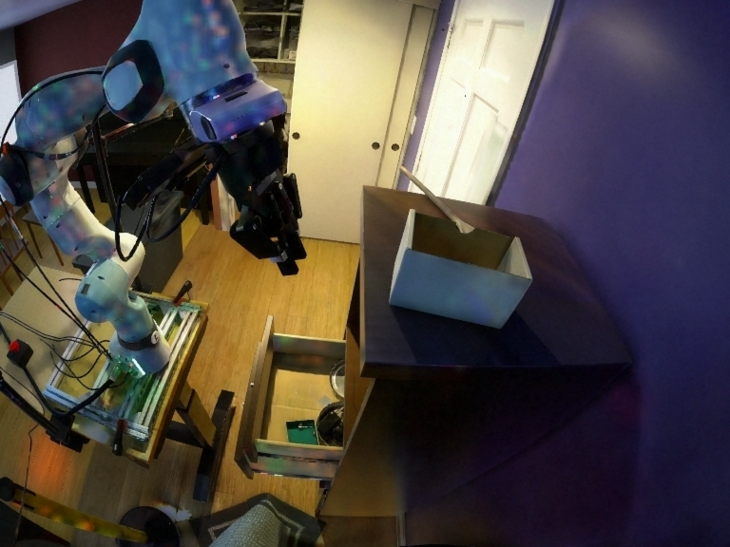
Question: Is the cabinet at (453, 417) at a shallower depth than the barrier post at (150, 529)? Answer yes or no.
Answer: yes

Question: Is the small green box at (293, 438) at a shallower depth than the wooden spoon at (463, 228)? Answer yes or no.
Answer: no

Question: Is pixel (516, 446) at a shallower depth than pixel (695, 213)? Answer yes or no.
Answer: no

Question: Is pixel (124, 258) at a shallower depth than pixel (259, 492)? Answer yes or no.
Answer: yes

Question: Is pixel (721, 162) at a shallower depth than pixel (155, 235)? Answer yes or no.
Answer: yes

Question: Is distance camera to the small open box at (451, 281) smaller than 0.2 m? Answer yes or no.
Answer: no

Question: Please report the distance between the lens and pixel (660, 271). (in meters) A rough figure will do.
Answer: 0.36

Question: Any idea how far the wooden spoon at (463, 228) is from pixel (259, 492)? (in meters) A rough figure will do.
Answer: 1.57

